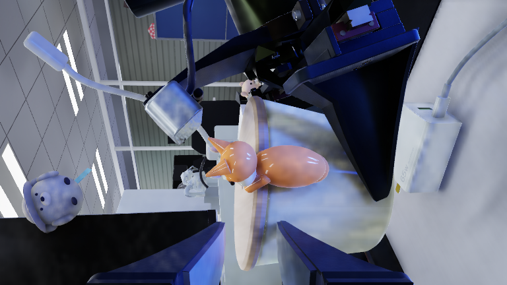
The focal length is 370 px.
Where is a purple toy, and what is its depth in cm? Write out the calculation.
Position in the image: (53, 208)
Edge pixels: (55, 170), (59, 225)
Size in pixels = √((59 - 55)² + (225 - 170)²) = 55 px
Real size ≈ 7.2 cm
Distance = focal length · real size / size in pixels = 370 · 7.2 / 55 = 48.4 cm
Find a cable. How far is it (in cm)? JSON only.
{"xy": [480, 45], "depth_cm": 25.1}
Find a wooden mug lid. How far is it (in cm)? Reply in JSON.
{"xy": [253, 231], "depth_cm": 17.8}
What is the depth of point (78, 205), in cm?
49.2
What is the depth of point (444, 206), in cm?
30.9
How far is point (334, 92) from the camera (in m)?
0.182
